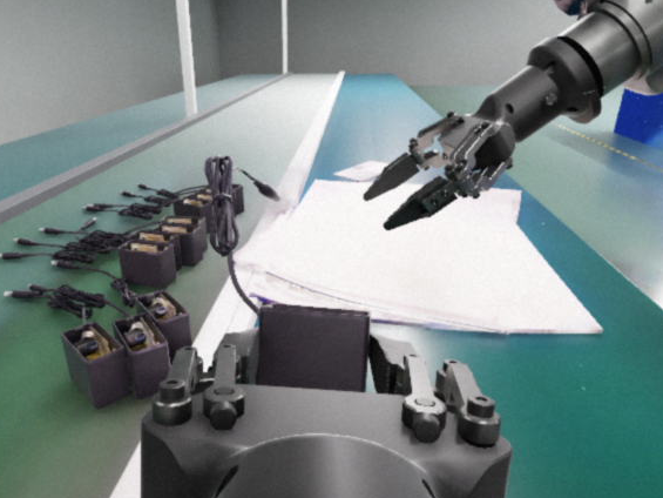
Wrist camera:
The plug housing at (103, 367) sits 0.312 m from the camera.
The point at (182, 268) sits 0.537 m from the camera.
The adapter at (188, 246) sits 0.527 m from the camera.
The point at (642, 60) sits 0.404 m from the camera.
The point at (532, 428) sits 0.327 m from the camera.
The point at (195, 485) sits 0.106 m from the camera.
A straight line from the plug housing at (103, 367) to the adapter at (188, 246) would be 0.230 m long.
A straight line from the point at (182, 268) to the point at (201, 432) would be 0.442 m long.
